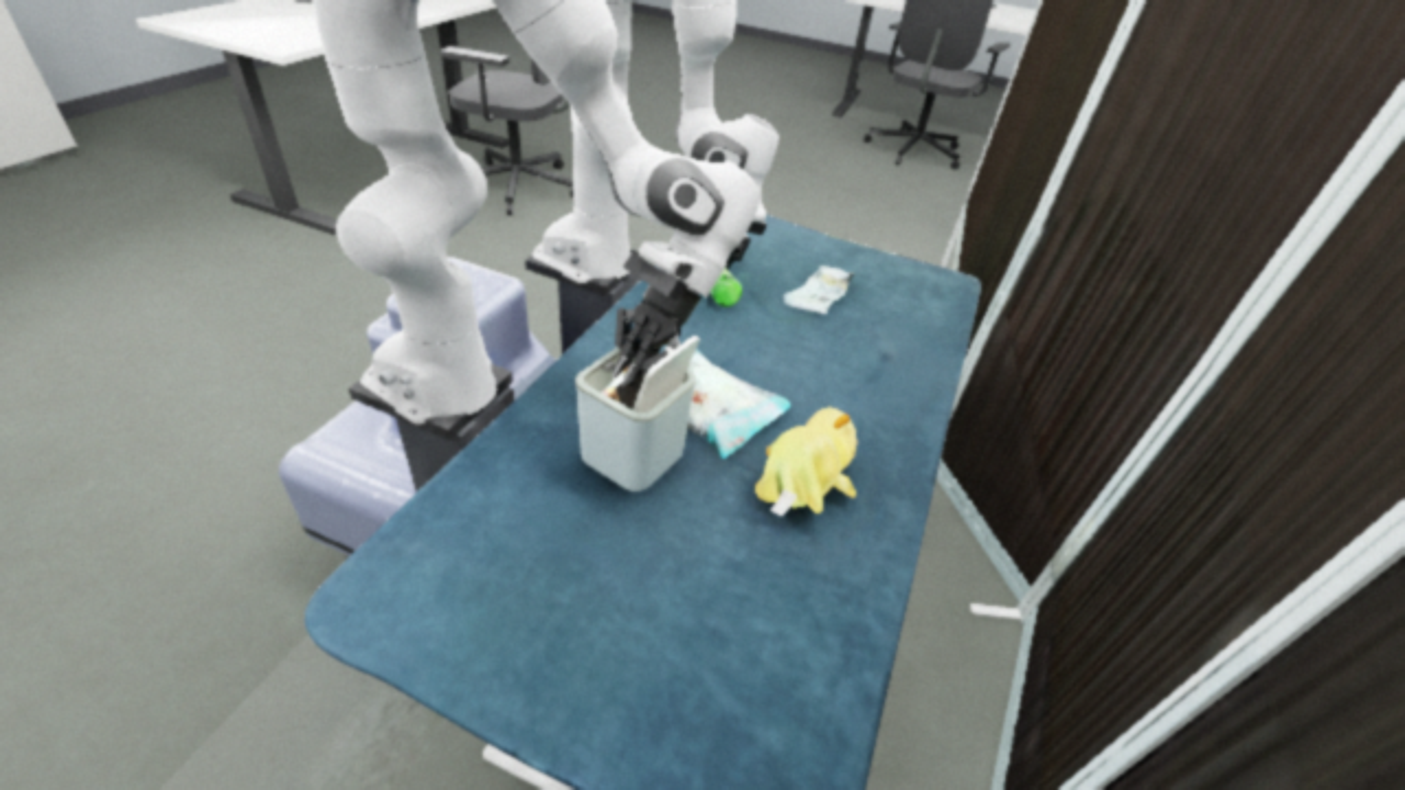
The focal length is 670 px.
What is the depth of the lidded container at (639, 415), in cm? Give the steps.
Actual size ≈ 16.3 cm
Edges: (580, 420), (688, 411)
Size in pixels = √((688 - 580)² + (420 - 411)²) = 108 px
Distance from the camera = focal length · actual size / size in pixels = 670 · 16.3 / 108 = 101.1 cm
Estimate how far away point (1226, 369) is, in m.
1.194
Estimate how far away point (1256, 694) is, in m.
0.712
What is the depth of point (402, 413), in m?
1.090
